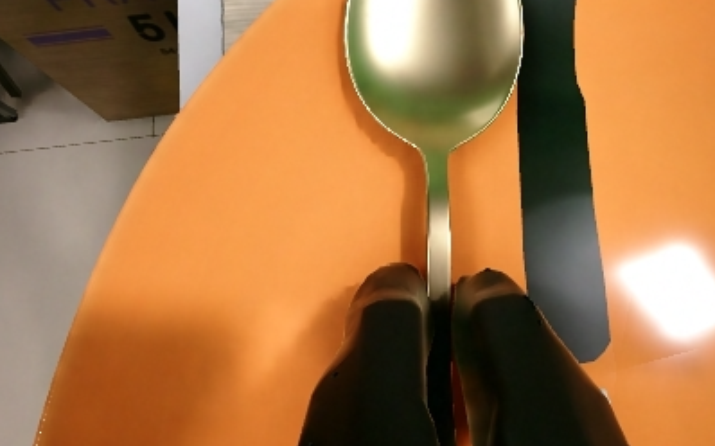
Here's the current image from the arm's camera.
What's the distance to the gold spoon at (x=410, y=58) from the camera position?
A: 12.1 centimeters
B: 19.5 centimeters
A: 12.1 centimeters
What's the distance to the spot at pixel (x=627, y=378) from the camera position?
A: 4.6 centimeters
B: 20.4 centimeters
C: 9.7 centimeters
C: 9.7 centimeters
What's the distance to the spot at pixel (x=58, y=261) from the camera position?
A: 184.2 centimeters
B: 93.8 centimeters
B: 93.8 centimeters
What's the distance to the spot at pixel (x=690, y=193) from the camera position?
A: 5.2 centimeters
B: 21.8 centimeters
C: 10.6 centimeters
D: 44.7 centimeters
C: 10.6 centimeters
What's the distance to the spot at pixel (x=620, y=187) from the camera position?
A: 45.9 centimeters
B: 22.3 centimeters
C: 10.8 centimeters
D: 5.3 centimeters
C: 10.8 centimeters
